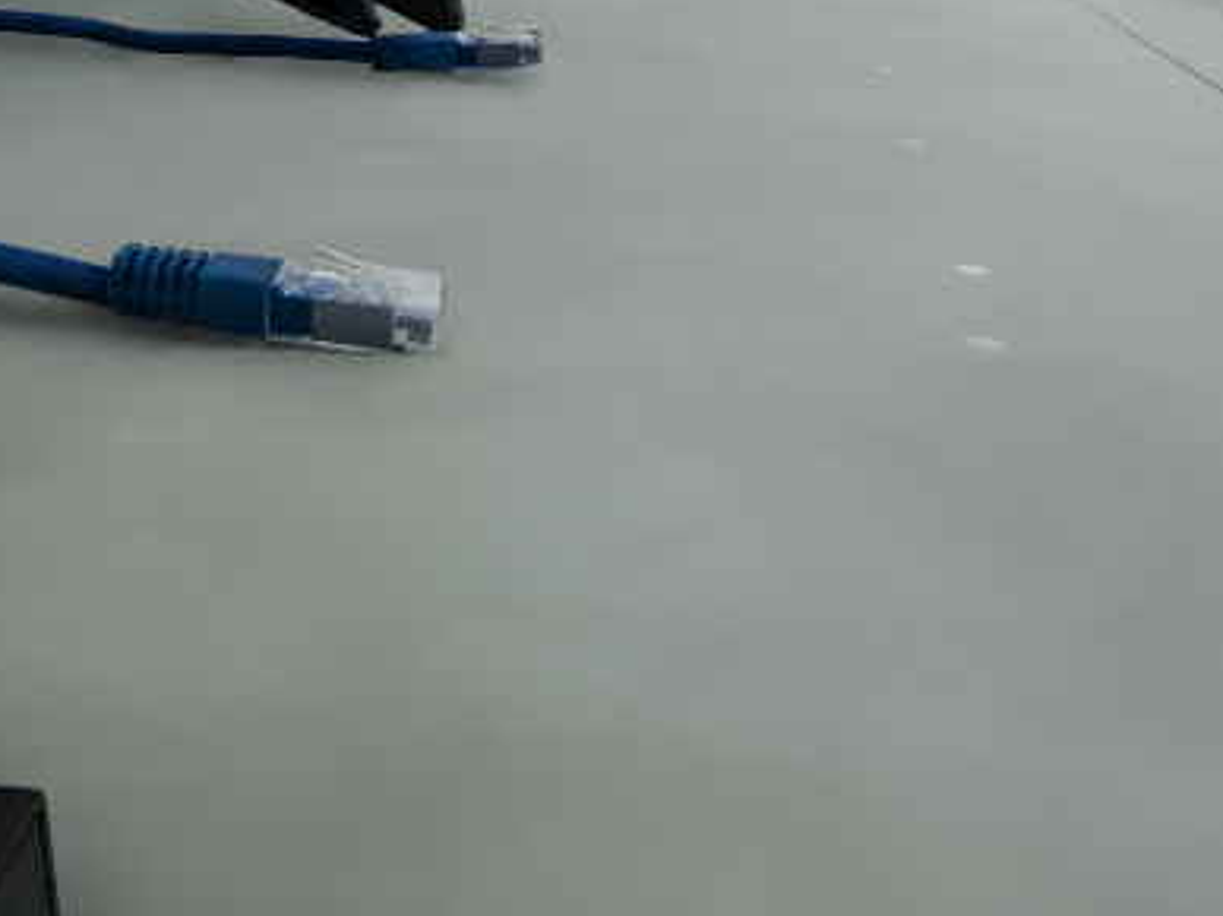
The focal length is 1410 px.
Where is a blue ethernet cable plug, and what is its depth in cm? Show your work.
Location: (225, 285)
Endpoints: (111, 270), (442, 311)
Apparent size = sqrt((442 - 111)**2 + (311 - 270)**2) = 334 px
Actual size ~ 4.2 cm
Depth = focal length * actual size / apparent size = 1410 * 4.2 / 334 = 17.7 cm
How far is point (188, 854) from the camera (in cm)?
9.7
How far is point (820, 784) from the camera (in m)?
0.109
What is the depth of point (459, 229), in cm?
23.6
